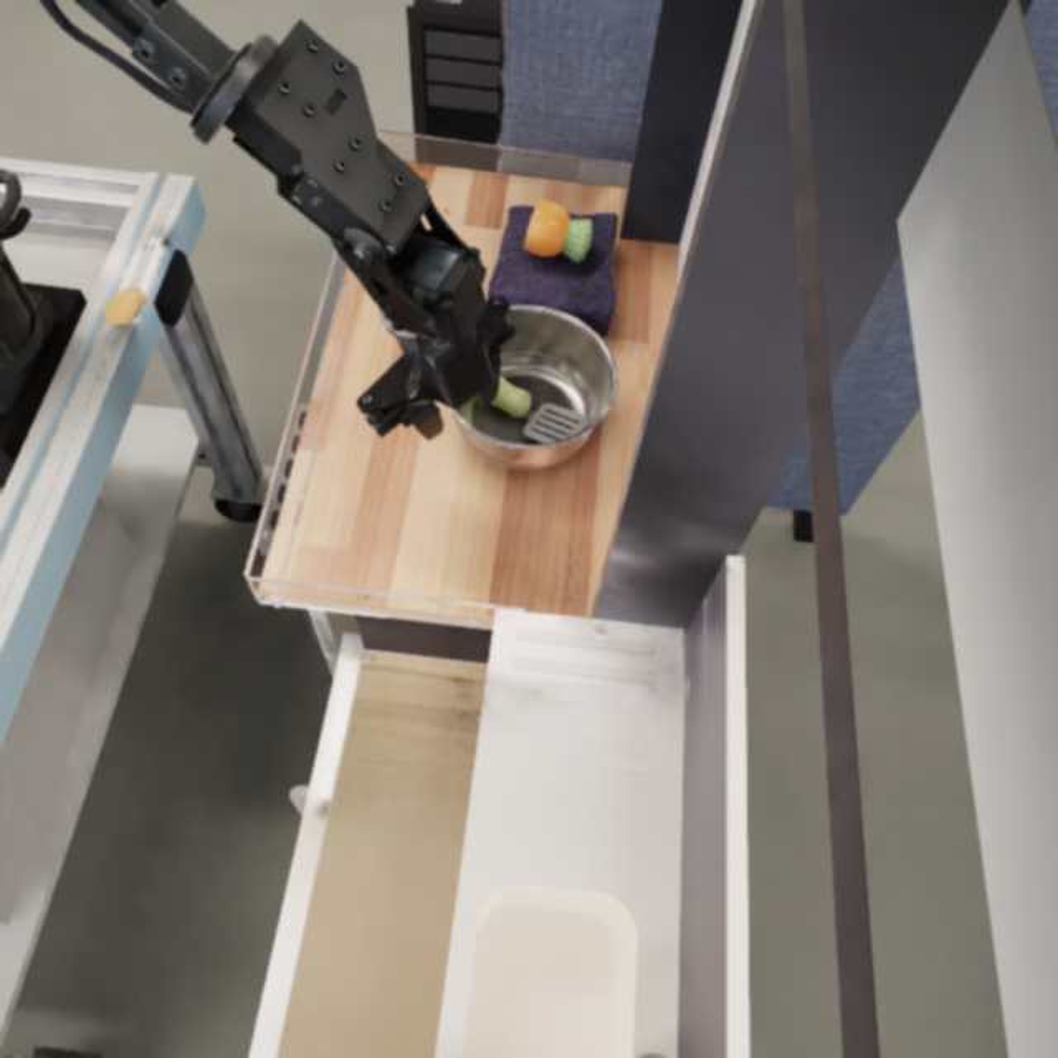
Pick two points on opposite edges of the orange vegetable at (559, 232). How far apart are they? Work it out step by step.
Real size: about 4.5 cm
Edges: (529, 224), (589, 241)
Size in pixels = sqrt((589 - 529)^2 + (241 - 224)^2) = 62 px
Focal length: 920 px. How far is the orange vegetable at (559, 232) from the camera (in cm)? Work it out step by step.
Distance = focal length * real size / size in pixels = 920 * 4.5 / 62 = 66.8 cm
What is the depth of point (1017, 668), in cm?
17.8
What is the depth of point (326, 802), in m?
0.574
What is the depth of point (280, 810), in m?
0.999
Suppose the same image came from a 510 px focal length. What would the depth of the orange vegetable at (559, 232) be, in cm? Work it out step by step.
Distance = focal length * real size / size in pixels = 510 * 4.5 / 62 = 37.0 cm
